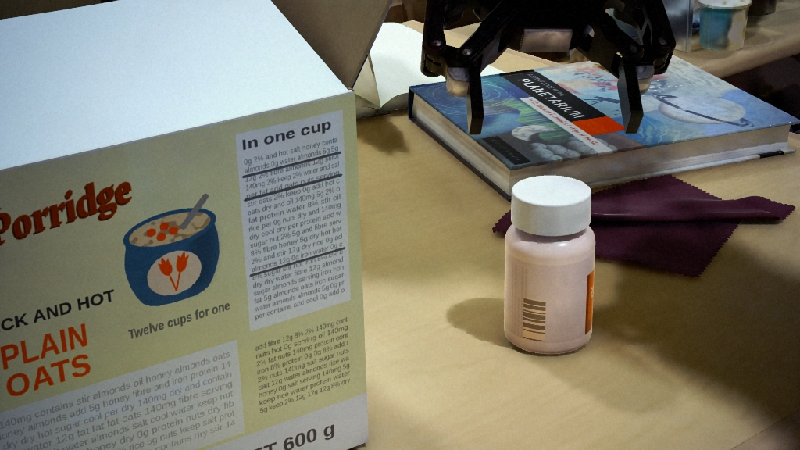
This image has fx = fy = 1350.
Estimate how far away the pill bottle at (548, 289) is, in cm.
75.8
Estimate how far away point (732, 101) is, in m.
1.06
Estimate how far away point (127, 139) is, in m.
0.55
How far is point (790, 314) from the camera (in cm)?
79.8
